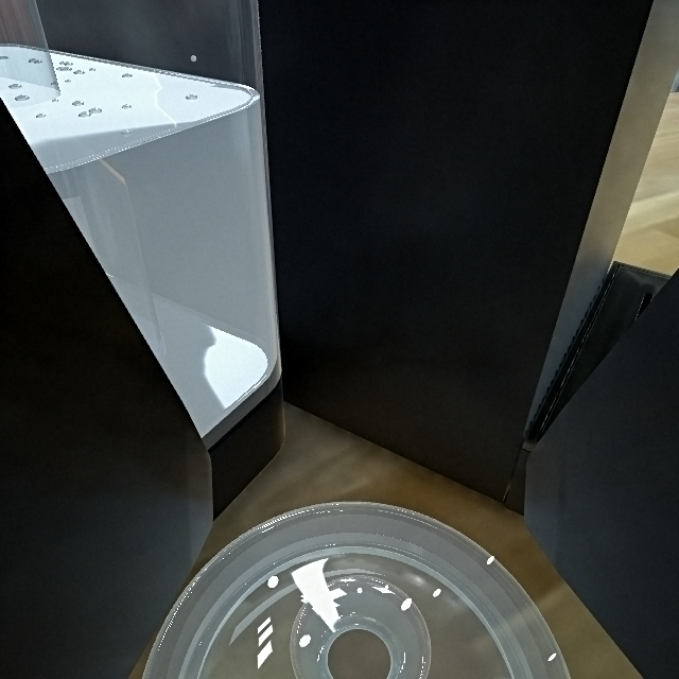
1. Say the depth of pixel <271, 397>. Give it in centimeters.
16.6 cm
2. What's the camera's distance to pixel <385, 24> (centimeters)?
11.4 cm
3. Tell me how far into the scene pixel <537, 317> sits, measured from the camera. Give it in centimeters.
13.0 cm
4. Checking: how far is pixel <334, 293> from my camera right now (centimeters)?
16.1 cm
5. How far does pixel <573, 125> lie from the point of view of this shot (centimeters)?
10.5 cm
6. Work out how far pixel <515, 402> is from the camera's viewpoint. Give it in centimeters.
14.6 cm
